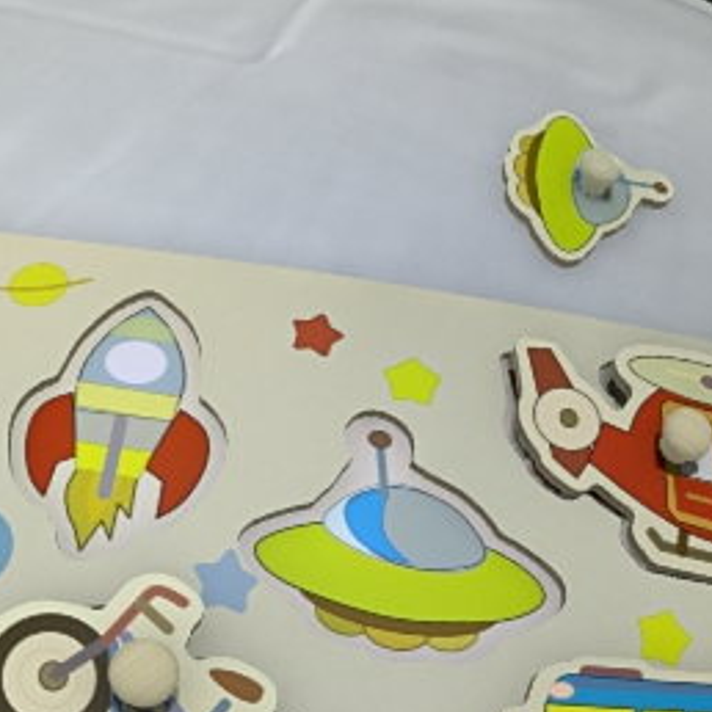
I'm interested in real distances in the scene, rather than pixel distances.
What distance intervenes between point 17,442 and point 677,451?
14.7cm

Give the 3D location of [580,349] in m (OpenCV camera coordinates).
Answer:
(0.056, -0.002, 0.219)

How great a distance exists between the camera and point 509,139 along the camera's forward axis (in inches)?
10.76

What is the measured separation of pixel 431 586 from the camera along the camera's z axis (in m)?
0.179

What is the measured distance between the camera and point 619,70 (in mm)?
310

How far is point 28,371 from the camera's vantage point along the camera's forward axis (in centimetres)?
19.1

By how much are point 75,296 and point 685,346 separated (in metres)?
0.156

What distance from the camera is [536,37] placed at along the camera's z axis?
1.029ft

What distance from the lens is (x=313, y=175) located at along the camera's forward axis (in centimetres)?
25.0

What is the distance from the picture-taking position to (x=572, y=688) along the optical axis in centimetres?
16.4

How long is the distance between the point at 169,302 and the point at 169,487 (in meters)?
0.048

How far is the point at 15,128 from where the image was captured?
24.7cm

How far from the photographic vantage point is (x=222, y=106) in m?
0.263

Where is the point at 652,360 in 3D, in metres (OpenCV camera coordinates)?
(0.074, 0.000, 0.214)

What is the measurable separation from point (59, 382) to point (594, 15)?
0.257 m

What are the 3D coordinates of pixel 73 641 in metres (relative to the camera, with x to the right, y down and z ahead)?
(-0.052, 0.053, 0.153)

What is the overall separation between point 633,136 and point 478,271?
9.4 cm

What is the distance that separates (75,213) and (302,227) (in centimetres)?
6.1
